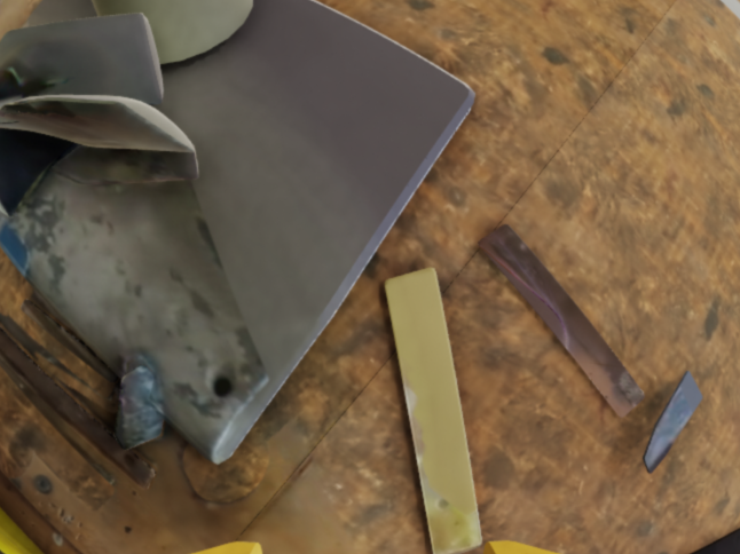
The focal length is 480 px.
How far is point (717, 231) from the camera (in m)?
0.181
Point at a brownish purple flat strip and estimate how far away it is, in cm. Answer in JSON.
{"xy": [545, 287], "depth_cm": 17.2}
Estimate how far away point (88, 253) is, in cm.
15.2
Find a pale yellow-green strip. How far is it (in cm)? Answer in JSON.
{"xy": [439, 485], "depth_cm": 16.6}
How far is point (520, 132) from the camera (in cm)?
17.6
